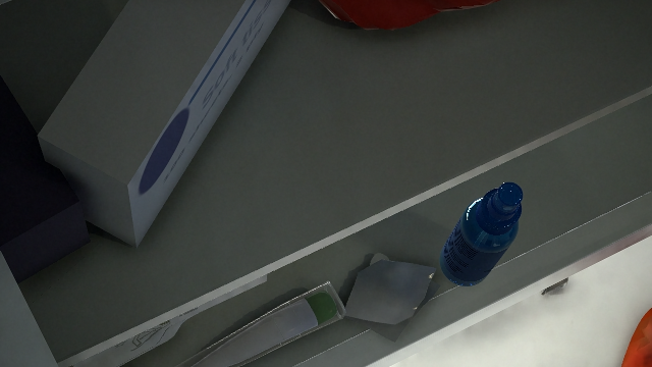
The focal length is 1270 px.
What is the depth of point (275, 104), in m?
0.519
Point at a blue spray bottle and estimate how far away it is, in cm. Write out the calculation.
Pixel: (460, 257)
Endpoints: (453, 230), (499, 260)
Size in the image = √((499 - 453)² + (260 - 230)²) = 55 px
Physical size ≈ 3.1 cm
Distance = focal length · physical size / size in the image = 1270 · 3.1 / 55 = 71.6 cm
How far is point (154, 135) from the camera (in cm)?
42.8
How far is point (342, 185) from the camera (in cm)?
51.0
